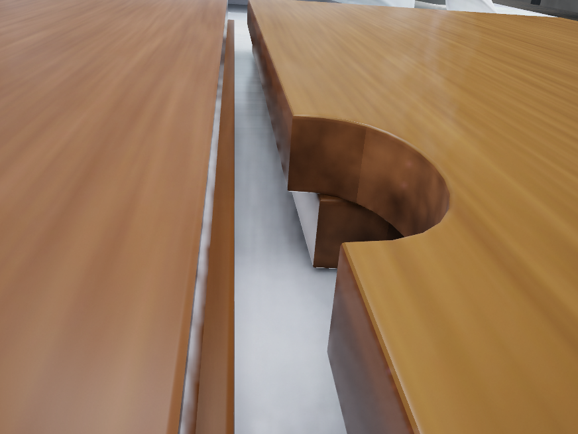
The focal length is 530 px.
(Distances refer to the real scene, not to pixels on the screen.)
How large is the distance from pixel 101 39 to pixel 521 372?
0.234m

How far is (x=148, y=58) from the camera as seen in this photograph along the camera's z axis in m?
0.212

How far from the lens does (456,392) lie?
58 mm

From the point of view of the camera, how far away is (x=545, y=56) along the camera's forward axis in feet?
0.948

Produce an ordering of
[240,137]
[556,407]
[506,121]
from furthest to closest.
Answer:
[240,137], [506,121], [556,407]

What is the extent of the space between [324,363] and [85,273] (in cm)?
7.6

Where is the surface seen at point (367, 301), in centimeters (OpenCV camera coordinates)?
(1.1, 1.2, 7.3)

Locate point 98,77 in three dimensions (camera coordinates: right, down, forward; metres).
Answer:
(-0.063, -0.046, 0.177)

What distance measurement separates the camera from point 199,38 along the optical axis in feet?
0.863

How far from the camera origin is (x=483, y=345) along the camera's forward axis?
0.216 feet

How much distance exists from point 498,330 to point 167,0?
0.419 metres

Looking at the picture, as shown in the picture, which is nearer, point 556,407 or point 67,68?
point 556,407

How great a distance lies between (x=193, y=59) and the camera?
0.216 m

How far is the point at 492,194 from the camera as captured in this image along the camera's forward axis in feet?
0.360

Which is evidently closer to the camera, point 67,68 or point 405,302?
point 405,302

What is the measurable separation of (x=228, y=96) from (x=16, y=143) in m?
0.157

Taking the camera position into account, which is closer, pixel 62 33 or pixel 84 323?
pixel 84 323

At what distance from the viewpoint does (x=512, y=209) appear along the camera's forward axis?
0.339 ft

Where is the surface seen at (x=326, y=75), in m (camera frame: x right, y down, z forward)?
(0.014, -0.054, 0.205)

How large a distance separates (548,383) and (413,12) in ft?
1.549

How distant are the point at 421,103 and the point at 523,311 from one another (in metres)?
0.114

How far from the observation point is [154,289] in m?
0.072

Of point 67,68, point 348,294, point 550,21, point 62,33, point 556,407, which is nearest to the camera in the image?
point 556,407
